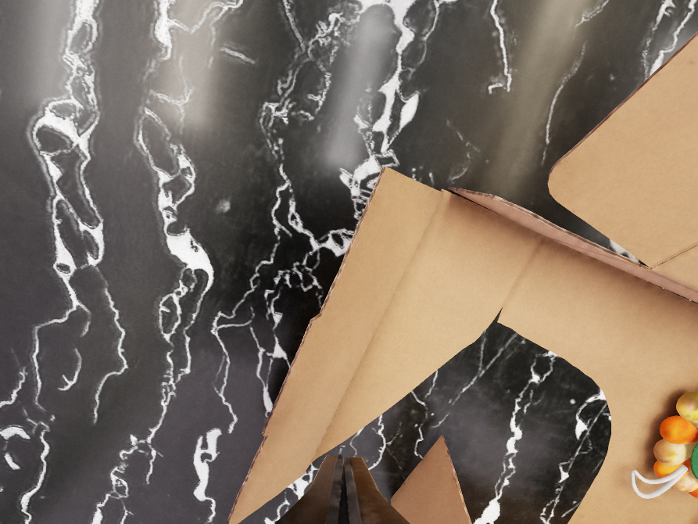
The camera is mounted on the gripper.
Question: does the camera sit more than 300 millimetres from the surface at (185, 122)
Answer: no

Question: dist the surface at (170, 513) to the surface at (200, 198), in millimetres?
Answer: 195 millimetres

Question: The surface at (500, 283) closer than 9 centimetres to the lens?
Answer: no

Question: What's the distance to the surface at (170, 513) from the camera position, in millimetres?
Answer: 232 millimetres

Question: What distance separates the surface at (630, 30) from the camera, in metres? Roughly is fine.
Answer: 0.18 metres

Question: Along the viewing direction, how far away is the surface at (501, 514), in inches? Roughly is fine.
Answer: 10 inches

